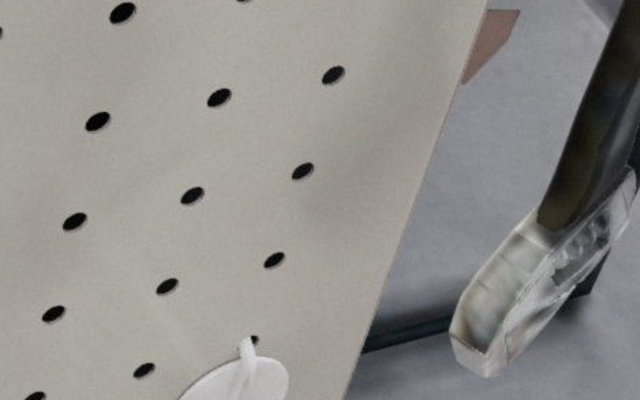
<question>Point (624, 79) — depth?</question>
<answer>39.8 centimeters</answer>
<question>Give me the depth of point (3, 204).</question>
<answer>47.4 centimeters</answer>
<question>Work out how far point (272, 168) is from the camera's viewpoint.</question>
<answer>51.3 centimeters</answer>
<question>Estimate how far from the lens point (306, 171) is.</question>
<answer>64.1 centimeters</answer>
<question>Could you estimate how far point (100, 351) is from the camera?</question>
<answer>52.8 centimeters</answer>
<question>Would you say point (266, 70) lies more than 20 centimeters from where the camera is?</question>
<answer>yes</answer>
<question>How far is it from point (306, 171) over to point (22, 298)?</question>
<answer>15.7 centimeters</answer>
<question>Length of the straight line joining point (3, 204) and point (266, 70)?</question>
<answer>6.3 centimeters</answer>
